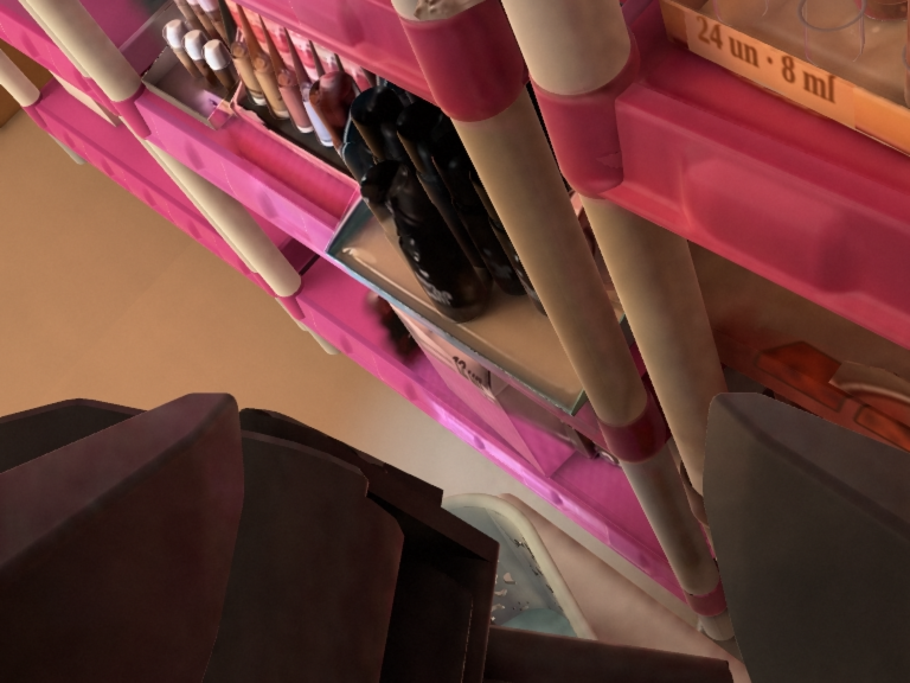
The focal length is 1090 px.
Pixel <286, 543> is the target. How far do I shift sideways and vertically to align?
To point right at pixel <286, 543>, I need to shift 0.03 metres left and 0.05 metres down.
Estimate the left/right move needed to align the gripper with pixel <820, 140>.
To line the gripper up with pixel <820, 140>, it needs to move 0.10 metres right.
Which one is less far from the gripper tips: pixel <448, 537> or the orange display tray at <892, 125>?
The fingertips lie closer to one of pixel <448, 537> and the orange display tray at <892, 125>: pixel <448, 537>.
Teleop check — nudging the hand 0.1 metres forward, would it still be short of pixel <820, 140>?
Yes
What distance along the pointing axis separates the jaws from pixel <286, 543>?
Only counting the approach direction, pixel <286, 543> is forward of the fingertip plane by 0.06 metres.
